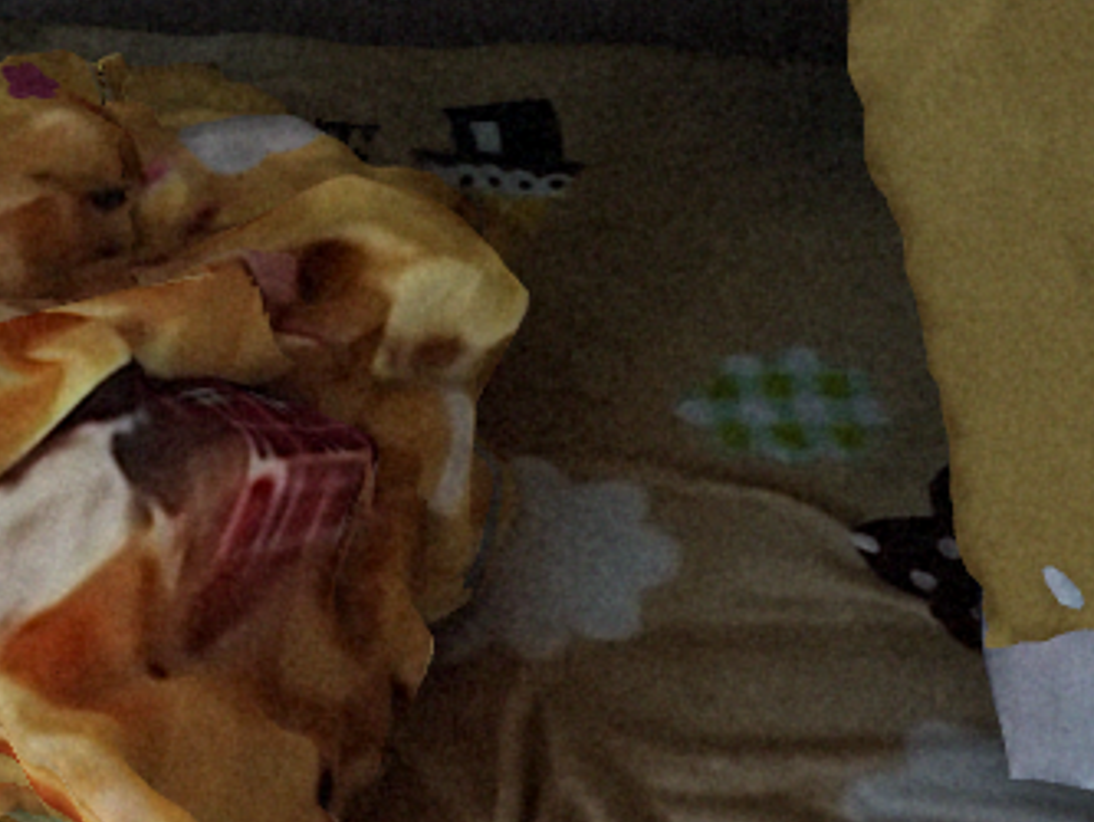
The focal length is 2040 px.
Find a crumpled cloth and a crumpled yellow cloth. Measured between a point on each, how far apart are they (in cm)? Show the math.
Crumpled cloth: pixel (21, 488), depth ≈ 94.2 cm
Crumpled yellow cloth: pixel (392, 241), depth ≈ 110.1 cm
Gap in the image plane ≈ 20.2 cm
Depth gap = 110.1 - 94.2 = 15.9 cm
Total distance = √(gap in the image plane² + depth gap²) = √(20.2² + 15.9²) = 25.7 cm
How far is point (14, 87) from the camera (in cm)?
125.5
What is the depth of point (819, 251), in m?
1.36
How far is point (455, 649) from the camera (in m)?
1.13
